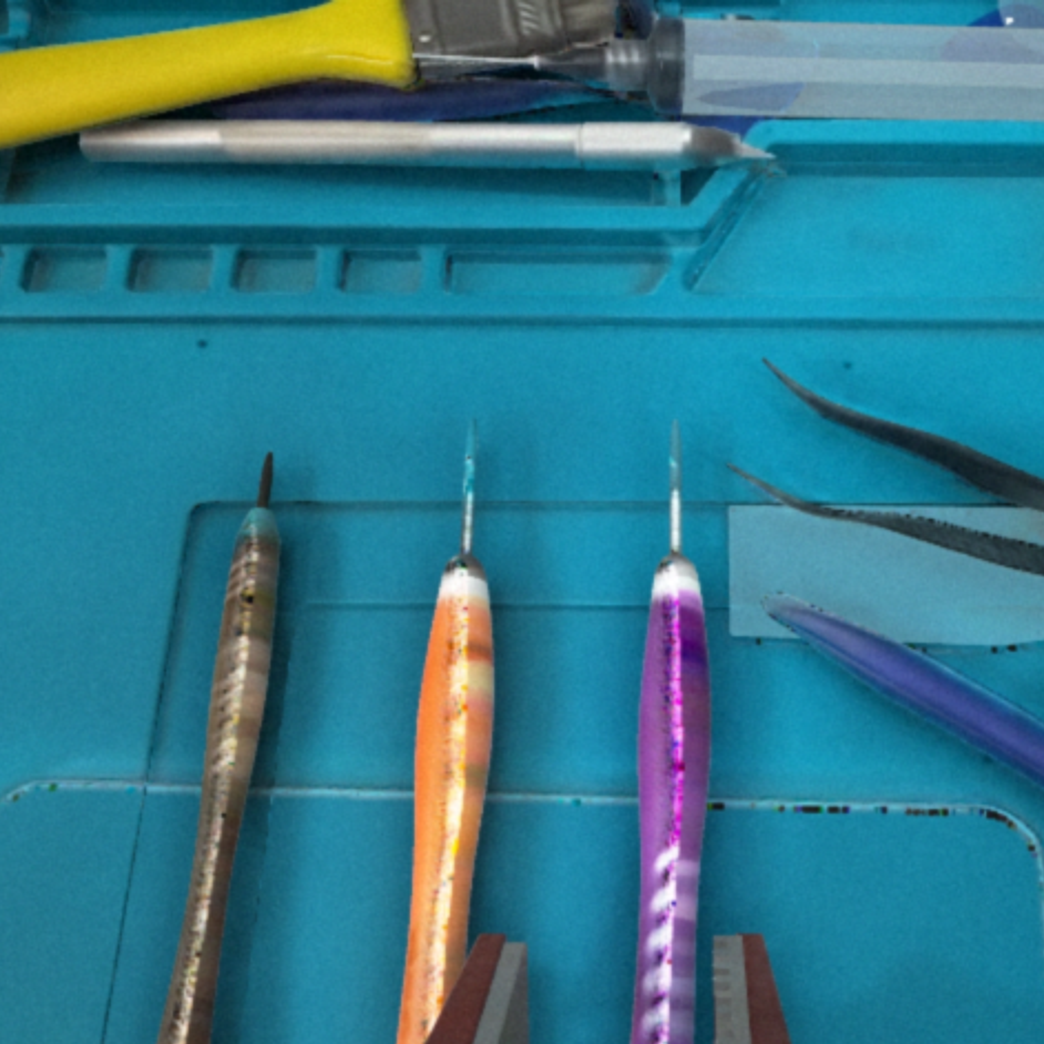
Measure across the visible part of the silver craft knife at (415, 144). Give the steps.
Actual size ≈ 12.8 cm
Endpoints: (80, 142), (753, 147)
Apparent size = √((753 − 80)² + (147 − 142)²) = 673 px
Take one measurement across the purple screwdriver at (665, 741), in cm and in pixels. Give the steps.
Actual size ≈ 1.1 cm
Endpoints: (638, 741), (711, 742)
Apparent size = √((711 − 638)² + (742 − 741)²) = 73 px
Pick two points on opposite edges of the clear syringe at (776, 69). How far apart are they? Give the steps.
Actual size ≈ 1.7 cm
Endpoints: (774, 115), (779, 20)
Apparent size = √((779 − 774)² + (115 − 20)²) = 95 px
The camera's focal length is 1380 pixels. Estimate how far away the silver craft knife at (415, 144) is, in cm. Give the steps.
Distance from the camera = focal length × actual size / apparent size = 1380 × 12.8 / 673 = 26.2 cm
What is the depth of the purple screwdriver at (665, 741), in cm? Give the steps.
Distance from the camera = focal length × actual size / apparent size = 1380 × 1.1 / 73 = 20.8 cm
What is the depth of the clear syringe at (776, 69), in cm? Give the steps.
Distance from the camera = focal length × actual size / apparent size = 1380 × 1.7 / 95 = 24.7 cm
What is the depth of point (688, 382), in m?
0.251
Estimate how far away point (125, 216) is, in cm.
25.4
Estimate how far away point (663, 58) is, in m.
0.254
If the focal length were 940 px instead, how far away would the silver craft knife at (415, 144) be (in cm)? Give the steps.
Distance from the camera = focal length × actual size / apparent size = 940 × 12.8 / 673 = 17.9 cm
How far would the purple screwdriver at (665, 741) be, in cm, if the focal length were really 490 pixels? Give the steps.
Distance from the camera = focal length × actual size / apparent size = 490 × 1.1 / 73 = 7.4 cm
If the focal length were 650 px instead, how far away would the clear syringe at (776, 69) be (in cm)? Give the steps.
Distance from the camera = focal length × actual size / apparent size = 650 × 1.7 / 95 = 11.6 cm
